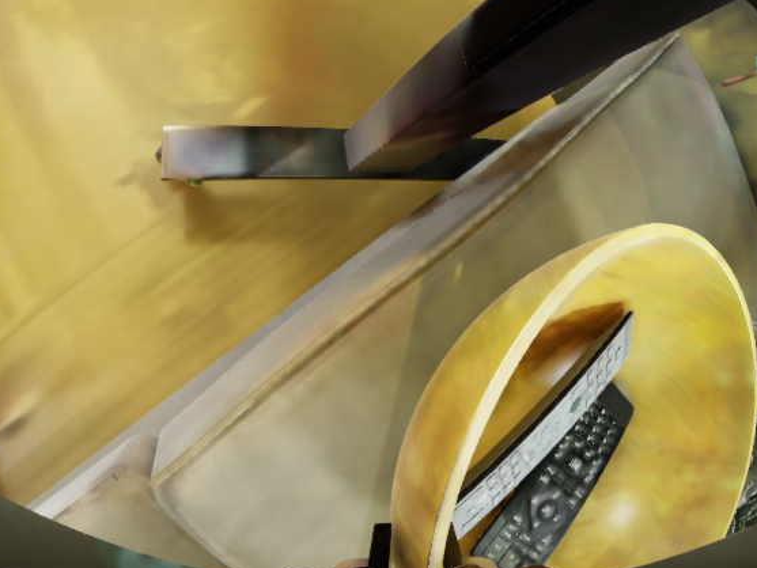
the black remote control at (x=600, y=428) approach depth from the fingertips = 11.9 centimeters.
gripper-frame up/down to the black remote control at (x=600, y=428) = Up by 0.6 centimeters.
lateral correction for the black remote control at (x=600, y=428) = Right.
